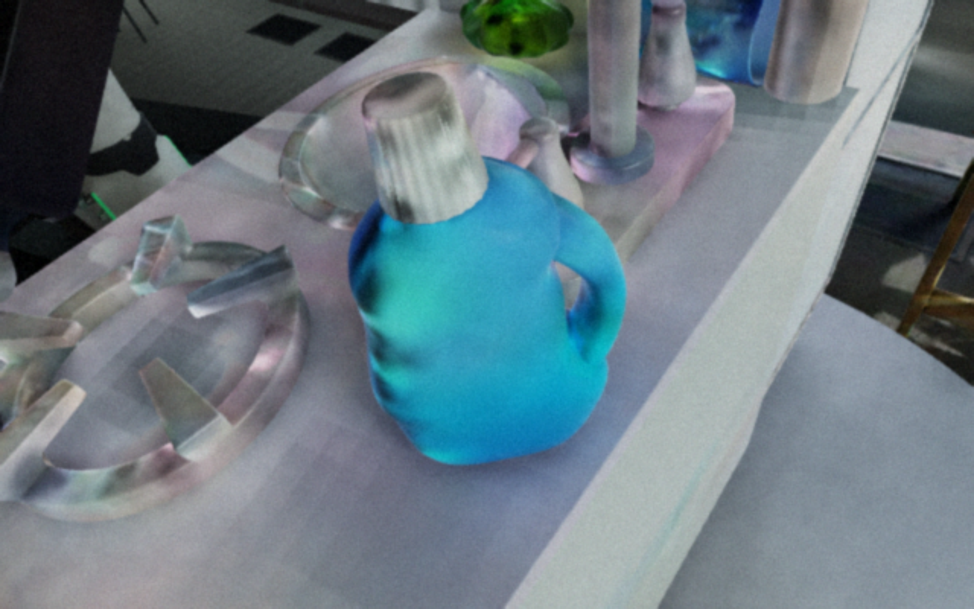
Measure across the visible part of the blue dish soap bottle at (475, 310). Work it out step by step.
True size ≈ 6.7 cm
Endpoints: (365, 335), (625, 278)
Size in pixels = √((625 - 365)² + (335 - 278)²) = 266 px
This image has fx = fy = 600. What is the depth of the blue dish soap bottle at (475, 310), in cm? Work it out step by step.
Distance = focal length · true size / size in pixels = 600 · 6.7 / 266 = 15.1 cm
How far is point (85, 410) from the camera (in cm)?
24.9
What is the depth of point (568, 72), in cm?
35.9
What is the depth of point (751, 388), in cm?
43.3
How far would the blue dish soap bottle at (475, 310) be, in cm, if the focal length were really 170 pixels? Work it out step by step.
Distance = focal length · true size / size in pixels = 170 · 6.7 / 266 = 4.3 cm
